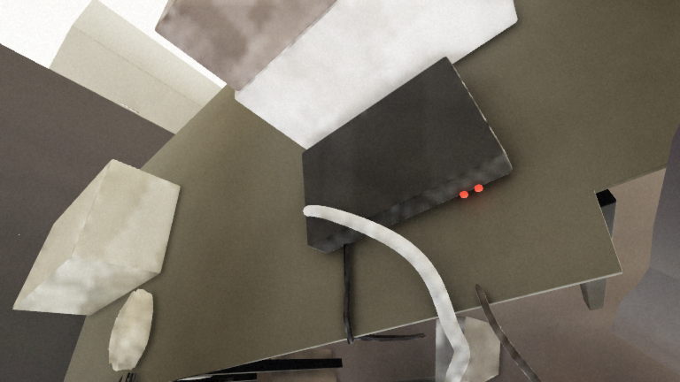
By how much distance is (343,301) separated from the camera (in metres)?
0.31

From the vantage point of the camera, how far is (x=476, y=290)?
0.25 meters

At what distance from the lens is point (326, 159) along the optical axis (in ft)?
1.25

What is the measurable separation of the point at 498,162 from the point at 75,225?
0.80 metres

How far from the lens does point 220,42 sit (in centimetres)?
30.6

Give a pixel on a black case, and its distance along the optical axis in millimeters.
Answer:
(382, 148), 328 millimeters

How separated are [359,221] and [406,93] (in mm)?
171

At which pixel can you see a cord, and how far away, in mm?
(324, 213), 296 mm

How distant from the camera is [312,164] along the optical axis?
1.296 feet

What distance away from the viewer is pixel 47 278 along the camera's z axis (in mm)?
594

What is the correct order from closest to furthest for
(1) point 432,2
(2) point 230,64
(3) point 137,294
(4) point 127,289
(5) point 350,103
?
(1) point 432,2, (2) point 230,64, (5) point 350,103, (3) point 137,294, (4) point 127,289

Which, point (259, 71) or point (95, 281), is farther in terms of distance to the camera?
point (95, 281)

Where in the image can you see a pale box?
(104, 217)

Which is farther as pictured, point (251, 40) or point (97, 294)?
point (97, 294)

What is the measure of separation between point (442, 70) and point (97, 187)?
0.73 metres

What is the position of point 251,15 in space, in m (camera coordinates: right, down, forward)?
(-0.088, -0.174, 0.289)

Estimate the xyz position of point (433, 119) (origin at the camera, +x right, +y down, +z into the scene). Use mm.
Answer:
(96, -73, 299)

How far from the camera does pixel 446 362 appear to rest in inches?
23.82

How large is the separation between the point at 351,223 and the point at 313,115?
193 mm

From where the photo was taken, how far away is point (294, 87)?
35.9 centimetres
